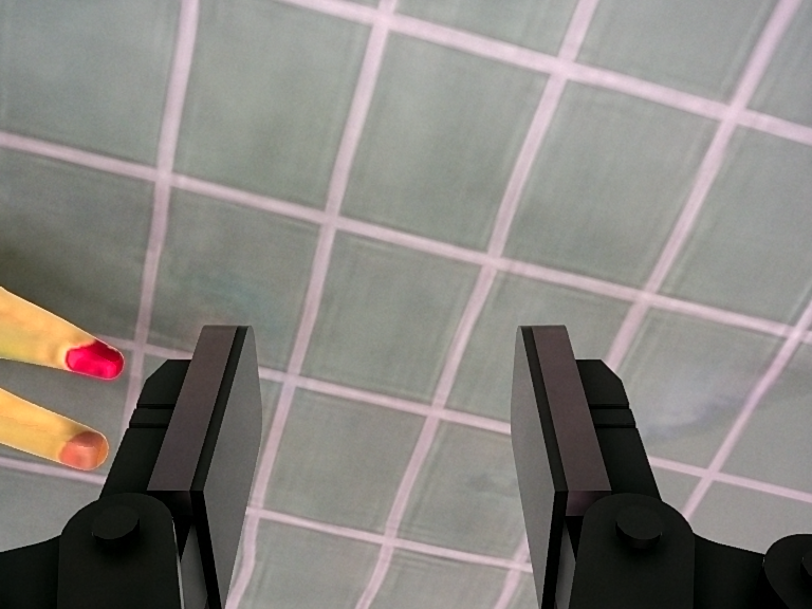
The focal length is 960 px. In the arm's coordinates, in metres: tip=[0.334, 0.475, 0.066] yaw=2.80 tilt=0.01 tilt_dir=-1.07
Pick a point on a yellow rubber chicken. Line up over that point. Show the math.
Yellow rubber chicken: pixel (28, 323)
Where the gripper would land: (395, 171)
Error right in the image ≈ -0.077 m
Error up in the image ≈ -0.022 m
Image right, in the arm's axes = (cos(yaw), sin(yaw)) = (cos(2.80), sin(2.80)) = (-0.942, 0.335)
Image up, in the arm's axes = (-sin(yaw), cos(yaw)) = (-0.335, -0.942)
Move = error right × image right + error up × image up = -0.077 × (-0.942, 0.335) + (-0.022) × (-0.335, -0.942) = (0.080, -0.005) m
Target = tip + move = (0.334, 0.475) + (0.080, -0.005) = (0.414, 0.470) m
Distance to move = √(0.080² + (-0.005)²) = 0.080 m
Lined up before moving (within 0.02 m)? 0.080 ≥ 0.02, so no
